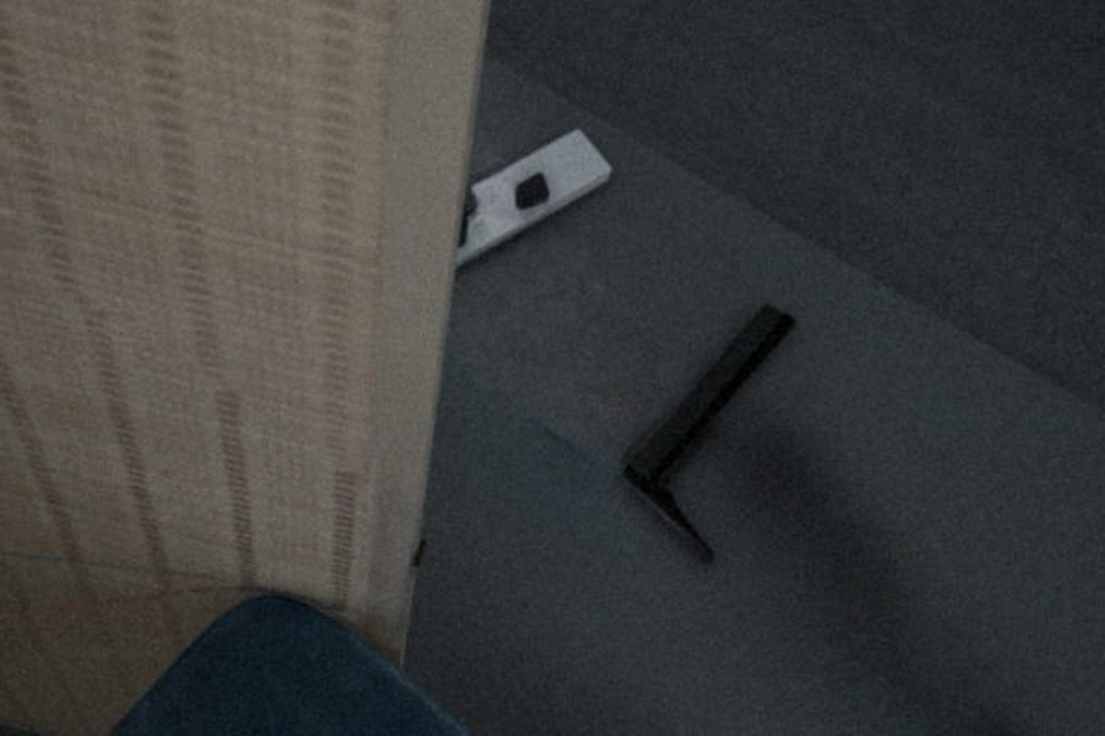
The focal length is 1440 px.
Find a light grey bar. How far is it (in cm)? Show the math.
Location: (570, 174)
Opposite edges: (504, 168), (536, 221)
Apparent span = √((536 - 504)² + (221 - 168)²) = 62 px
Real span ≈ 9.2 cm
Depth = focal length × real span / apparent span = 1440 × 9.2 / 62 = 213.7 cm
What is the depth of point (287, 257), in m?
0.635
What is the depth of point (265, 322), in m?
0.690
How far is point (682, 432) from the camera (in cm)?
192.1
